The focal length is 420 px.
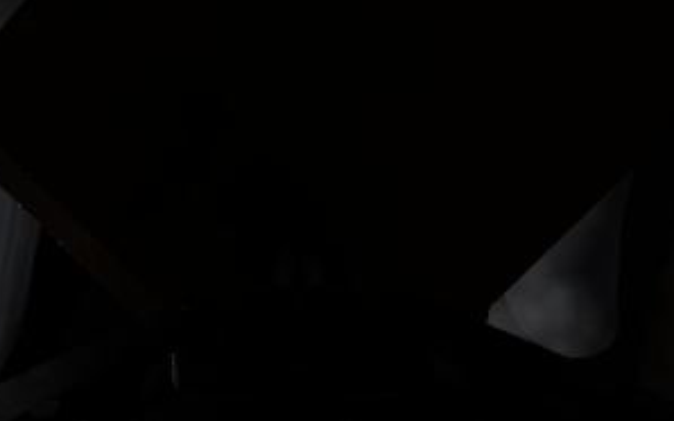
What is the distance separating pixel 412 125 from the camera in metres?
0.15

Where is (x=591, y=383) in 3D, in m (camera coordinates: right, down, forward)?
(0.043, 0.028, 0.086)

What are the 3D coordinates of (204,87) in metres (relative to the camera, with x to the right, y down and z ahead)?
(-0.050, -0.047, 0.146)

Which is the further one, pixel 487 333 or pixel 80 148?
pixel 80 148

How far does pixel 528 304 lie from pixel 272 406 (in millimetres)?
509

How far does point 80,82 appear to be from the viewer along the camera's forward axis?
142 mm

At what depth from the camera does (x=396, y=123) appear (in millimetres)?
153

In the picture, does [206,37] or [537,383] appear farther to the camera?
[206,37]

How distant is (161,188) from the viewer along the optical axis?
0.15 metres

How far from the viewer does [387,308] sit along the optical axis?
0.11m

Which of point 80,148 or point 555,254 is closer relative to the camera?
point 80,148

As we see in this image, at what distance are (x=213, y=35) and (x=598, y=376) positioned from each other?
5.56 inches

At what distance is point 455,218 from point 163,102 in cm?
11.5

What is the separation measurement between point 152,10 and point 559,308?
508 mm

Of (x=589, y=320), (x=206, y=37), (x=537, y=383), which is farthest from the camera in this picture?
(x=589, y=320)

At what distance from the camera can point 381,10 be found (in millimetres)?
144

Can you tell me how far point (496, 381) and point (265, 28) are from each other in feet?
0.41

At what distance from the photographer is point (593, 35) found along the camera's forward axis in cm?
15.1

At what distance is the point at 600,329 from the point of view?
50.8cm

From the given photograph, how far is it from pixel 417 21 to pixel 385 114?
0.04 meters

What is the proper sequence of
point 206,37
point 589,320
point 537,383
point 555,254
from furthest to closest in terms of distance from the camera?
point 555,254 > point 589,320 > point 206,37 > point 537,383

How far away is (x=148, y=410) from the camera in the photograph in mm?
102

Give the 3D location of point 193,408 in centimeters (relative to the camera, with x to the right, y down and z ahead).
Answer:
(-2.1, 2.7, 6.4)
